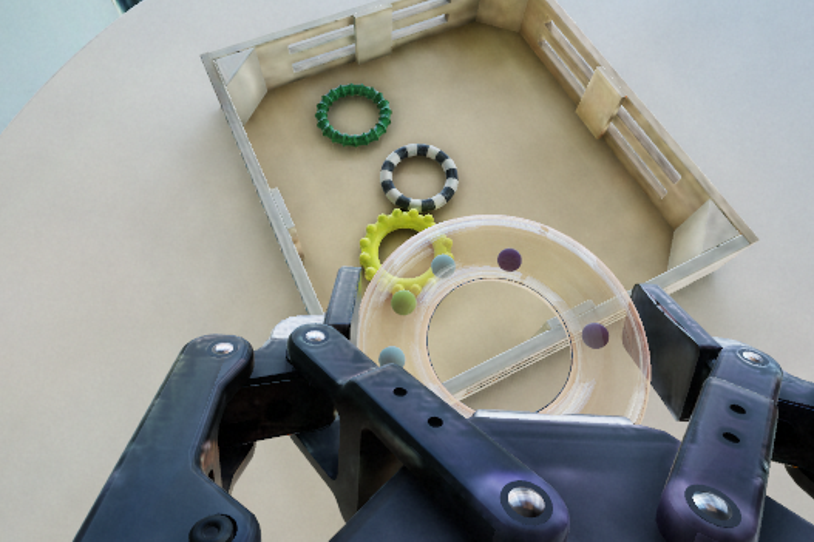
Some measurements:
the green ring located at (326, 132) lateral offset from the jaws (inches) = 3.5 left
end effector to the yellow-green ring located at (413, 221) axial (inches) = 8.1
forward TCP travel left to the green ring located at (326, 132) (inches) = 10.5
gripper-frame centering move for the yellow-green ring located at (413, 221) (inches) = 0.8 left, then 2.0 down
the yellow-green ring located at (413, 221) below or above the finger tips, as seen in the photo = above
